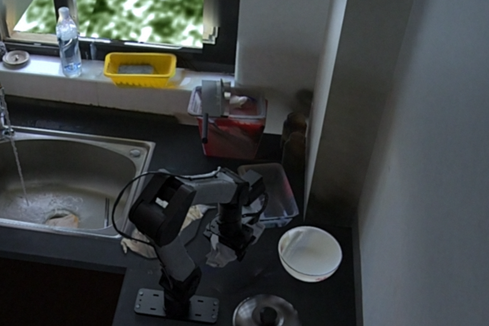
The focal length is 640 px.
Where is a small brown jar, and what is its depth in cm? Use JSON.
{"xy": [292, 164], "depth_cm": 189.6}
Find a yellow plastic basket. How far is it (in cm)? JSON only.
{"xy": [155, 81], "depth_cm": 197.3}
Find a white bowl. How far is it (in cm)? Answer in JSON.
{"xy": [325, 253], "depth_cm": 166.3}
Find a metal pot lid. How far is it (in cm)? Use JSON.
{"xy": [264, 315], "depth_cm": 150.5}
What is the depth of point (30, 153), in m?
2.079
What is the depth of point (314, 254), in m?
1.674
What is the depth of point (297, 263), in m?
1.658
